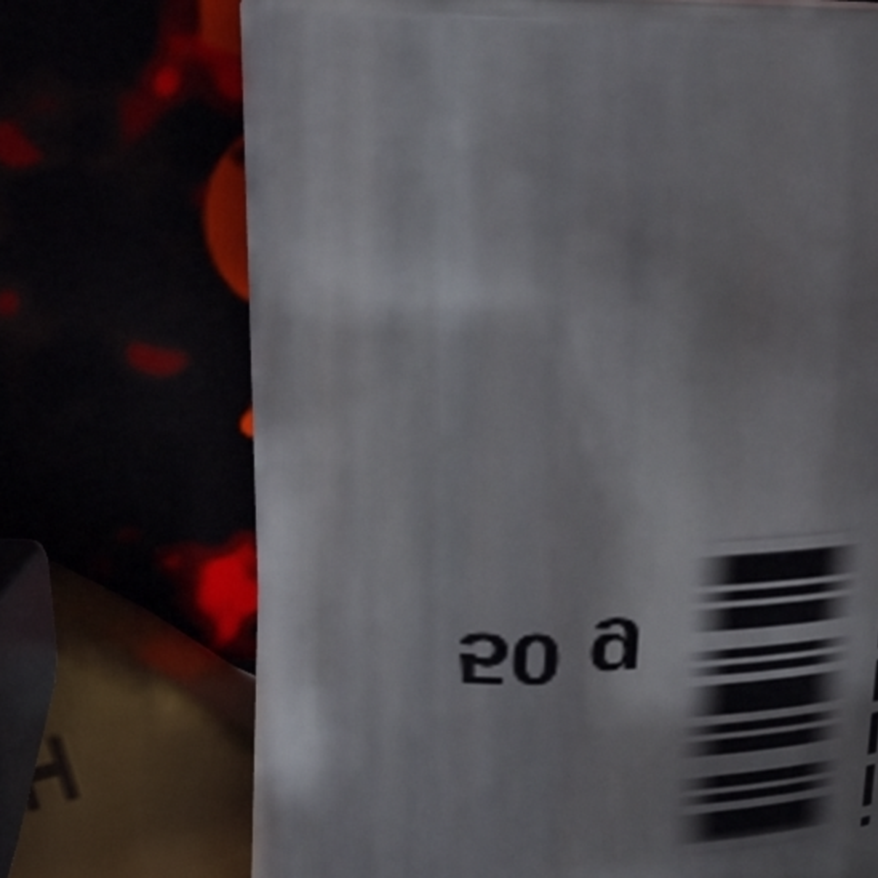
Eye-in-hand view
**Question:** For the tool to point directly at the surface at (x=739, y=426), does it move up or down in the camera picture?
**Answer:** Up.

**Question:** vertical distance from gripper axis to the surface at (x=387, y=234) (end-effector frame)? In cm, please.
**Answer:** Up by 2.5cm.

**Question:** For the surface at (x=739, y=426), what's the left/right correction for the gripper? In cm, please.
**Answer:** Right by 0.9cm.

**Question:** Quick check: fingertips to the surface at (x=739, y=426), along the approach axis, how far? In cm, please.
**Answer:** 0.7cm.

